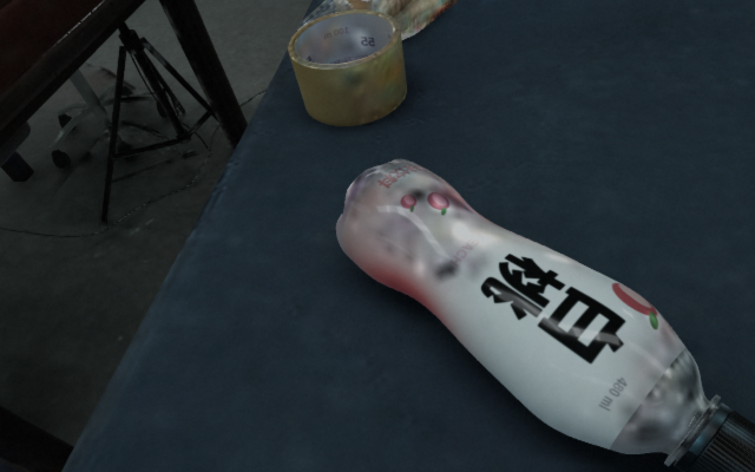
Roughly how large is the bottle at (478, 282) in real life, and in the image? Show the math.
Physical size ≈ 17.9 cm
Edge pixels: (345, 194), (701, 431)
Size in the image = √((701 − 345)² + (431 − 194)²) = 428 px
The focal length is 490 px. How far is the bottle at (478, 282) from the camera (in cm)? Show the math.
Distance from the camera = focal length × physical size / size in the image = 490 × 17.9 / 428 = 20.5 cm
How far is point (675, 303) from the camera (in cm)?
25.8
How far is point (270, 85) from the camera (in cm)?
46.1
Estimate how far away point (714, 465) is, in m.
0.170
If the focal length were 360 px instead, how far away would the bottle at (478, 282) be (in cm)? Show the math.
Distance from the camera = focal length × physical size / size in the image = 360 × 17.9 / 428 = 15.1 cm
